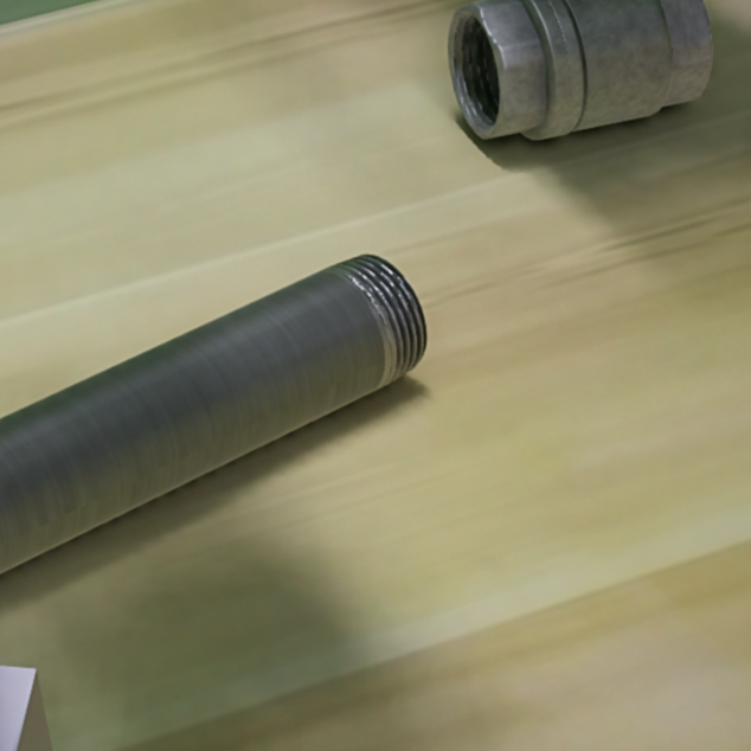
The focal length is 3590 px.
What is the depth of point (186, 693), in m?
0.777
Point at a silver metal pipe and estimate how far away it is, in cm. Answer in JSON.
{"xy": [312, 348], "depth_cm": 84.6}
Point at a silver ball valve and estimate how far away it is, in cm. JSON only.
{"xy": [621, 47], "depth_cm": 95.9}
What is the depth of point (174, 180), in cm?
97.2
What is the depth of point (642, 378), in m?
0.876
